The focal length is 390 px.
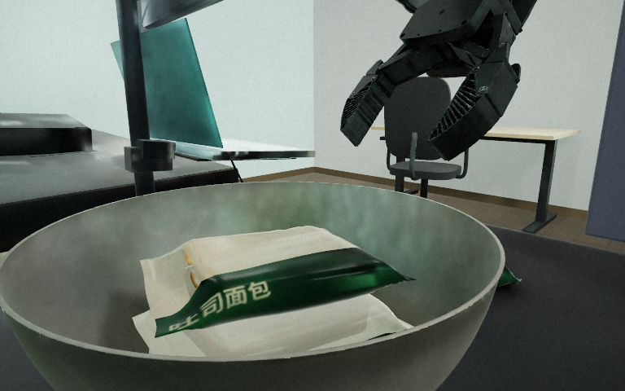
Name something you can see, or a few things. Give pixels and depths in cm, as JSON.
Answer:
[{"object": "wrapped bread pack", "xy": [267, 273], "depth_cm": 22.1}]

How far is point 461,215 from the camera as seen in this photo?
28.1cm

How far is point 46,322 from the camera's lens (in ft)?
0.72

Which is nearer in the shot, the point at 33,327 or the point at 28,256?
the point at 33,327

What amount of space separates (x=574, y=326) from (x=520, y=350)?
0.268ft

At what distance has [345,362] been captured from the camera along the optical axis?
0.13 meters

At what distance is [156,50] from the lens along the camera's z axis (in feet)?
2.68

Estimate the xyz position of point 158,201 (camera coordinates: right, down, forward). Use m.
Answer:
(-0.138, 0.005, 0.346)

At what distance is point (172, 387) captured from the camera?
12.5 cm

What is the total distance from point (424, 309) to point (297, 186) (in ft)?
0.57

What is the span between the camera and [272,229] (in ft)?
1.29

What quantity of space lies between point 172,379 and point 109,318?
0.602 feet

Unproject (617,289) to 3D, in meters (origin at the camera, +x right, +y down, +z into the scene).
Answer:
(0.356, 0.110, 0.454)

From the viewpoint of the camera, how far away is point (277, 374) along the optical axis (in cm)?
12.4

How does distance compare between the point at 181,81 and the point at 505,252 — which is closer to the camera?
the point at 505,252

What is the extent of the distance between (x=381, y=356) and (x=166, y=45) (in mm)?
802

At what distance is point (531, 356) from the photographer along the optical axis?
0.34 m

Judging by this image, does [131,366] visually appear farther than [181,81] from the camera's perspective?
No
